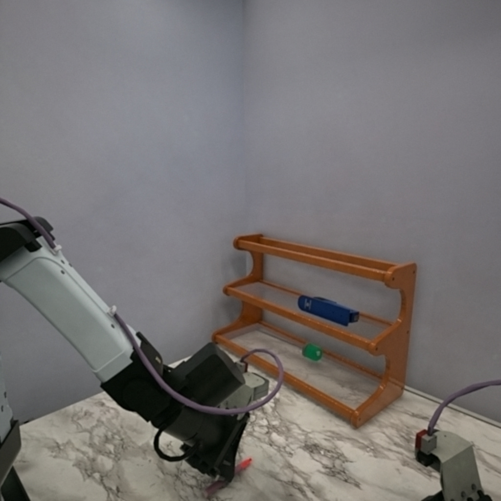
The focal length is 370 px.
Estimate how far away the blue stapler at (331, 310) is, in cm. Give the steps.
Real size ≈ 15.3 cm
Endpoints: (298, 298), (358, 320)
Apparent size = √((358 − 298)² + (320 − 298)²) = 64 px
Depth = focal length × real size / apparent size = 370 × 15.3 / 64 = 88.5 cm
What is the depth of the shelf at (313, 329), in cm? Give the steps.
Real size ≈ 34.3 cm
Endpoints: (302, 392), (329, 250)
Apparent size = √((329 − 302)² + (392 − 250)²) = 145 px
Depth = focal length × real size / apparent size = 370 × 34.3 / 145 = 87.5 cm
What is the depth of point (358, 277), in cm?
93.4
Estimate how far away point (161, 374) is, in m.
0.486
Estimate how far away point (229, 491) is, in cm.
58.4
